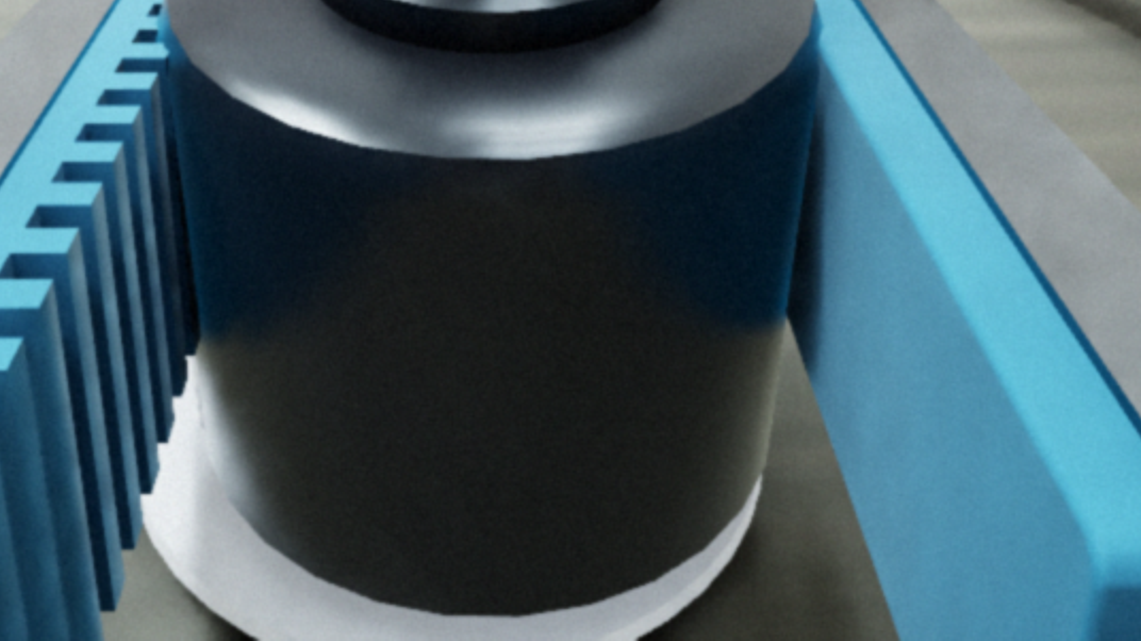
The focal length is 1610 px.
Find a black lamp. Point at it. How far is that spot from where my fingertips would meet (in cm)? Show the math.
Where the fingertips would meet: at (486, 124), depth ≈ 8.8 cm
Black lamp: at (471, 305), depth ≈ 7.1 cm
Ahead = object depth - fingertip depth = 7.1 - 8.8 = -1.7 cm
Right of the fingertips ≈ -0.1 cm
Down from the fingertips ≈ 0.9 cm
Straight-line distance = √(ahead² + right² + down²) = √((-1.7)² + (-0.1)² + 0.9²) = 1.9 cm
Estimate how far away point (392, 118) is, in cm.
6.8
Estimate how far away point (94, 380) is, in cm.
6.1
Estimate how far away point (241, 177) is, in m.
0.072
